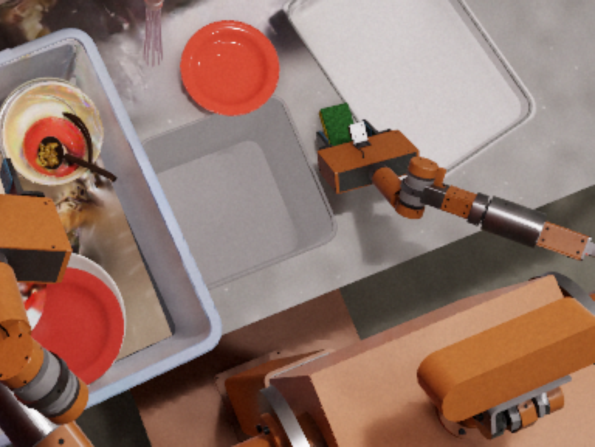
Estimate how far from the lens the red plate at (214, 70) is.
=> Approximately 1.84 m.
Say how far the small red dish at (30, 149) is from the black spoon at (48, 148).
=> Approximately 0.03 m.
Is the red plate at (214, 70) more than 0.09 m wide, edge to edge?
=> Yes.
